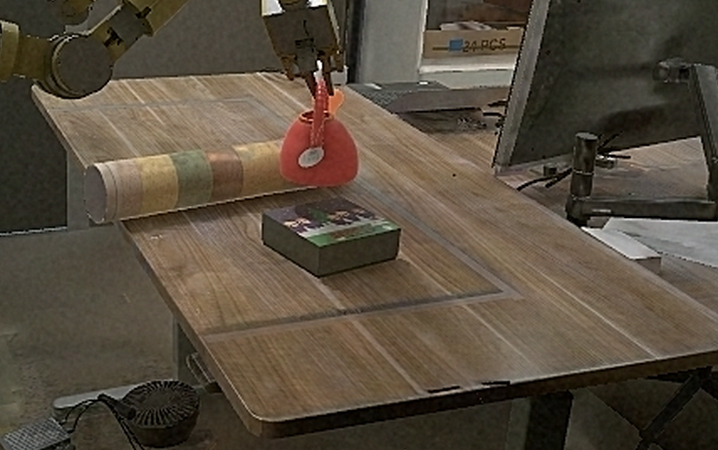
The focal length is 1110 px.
depth to the red watering can near x=324, y=150 - 1.69 m
depth to the multicoloured roll near x=173, y=188 - 1.77 m
depth to the surface at x=648, y=78 - 2.22 m
depth to the surface at x=56, y=14 - 2.01 m
depth to the surface at x=658, y=32 - 2.17 m
depth to the surface at x=165, y=334 - 3.24 m
the red watering can near x=324, y=150 to the multicoloured roll near x=173, y=188 straight line - 0.27 m
